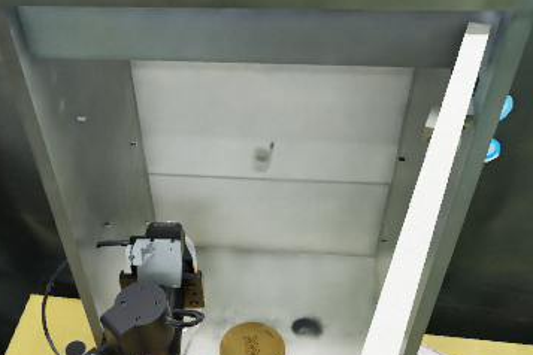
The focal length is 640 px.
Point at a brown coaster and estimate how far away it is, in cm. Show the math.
Location: (239, 351)
Edge pixels: (219, 351), (285, 351)
Size in the image = 285 - 219 = 66 px
Real size ≈ 9.7 cm
Depth = focal length * real size / size in the image = 640 * 9.7 / 66 = 94.1 cm
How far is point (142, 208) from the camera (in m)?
0.982
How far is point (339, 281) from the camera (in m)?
1.046
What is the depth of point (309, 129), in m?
0.900
